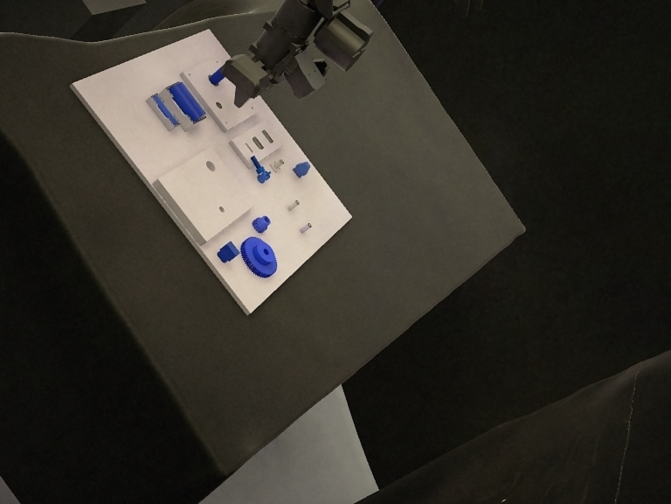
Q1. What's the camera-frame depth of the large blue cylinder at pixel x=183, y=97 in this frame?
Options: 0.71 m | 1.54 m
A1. 1.54 m

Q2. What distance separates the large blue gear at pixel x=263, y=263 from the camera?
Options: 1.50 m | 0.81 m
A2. 1.50 m

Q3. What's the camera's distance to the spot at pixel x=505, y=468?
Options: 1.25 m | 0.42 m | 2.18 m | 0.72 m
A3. 2.18 m

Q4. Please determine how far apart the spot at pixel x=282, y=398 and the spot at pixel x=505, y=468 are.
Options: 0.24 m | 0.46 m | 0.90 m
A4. 0.90 m

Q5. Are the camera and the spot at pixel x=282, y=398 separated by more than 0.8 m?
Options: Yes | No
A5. Yes

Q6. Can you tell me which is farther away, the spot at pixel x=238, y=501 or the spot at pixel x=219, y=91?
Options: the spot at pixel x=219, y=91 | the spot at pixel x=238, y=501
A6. the spot at pixel x=238, y=501

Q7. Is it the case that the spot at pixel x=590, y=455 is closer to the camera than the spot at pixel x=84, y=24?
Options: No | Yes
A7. No

